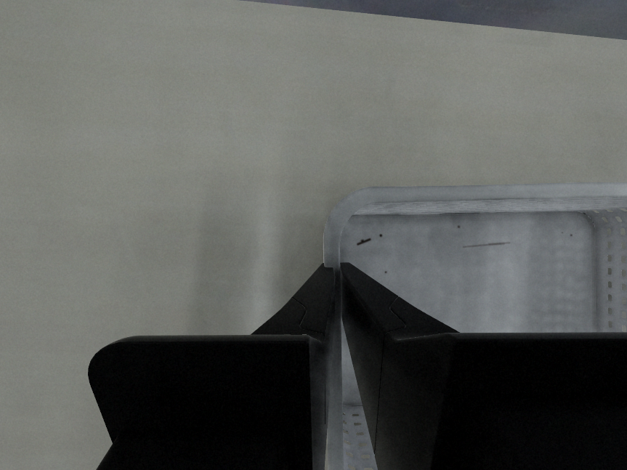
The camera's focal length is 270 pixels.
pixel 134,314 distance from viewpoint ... 193 mm.
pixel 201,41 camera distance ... 216 mm.
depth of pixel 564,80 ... 242 mm.
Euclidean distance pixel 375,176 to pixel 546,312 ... 156 mm.
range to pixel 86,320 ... 190 mm.
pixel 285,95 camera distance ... 218 mm.
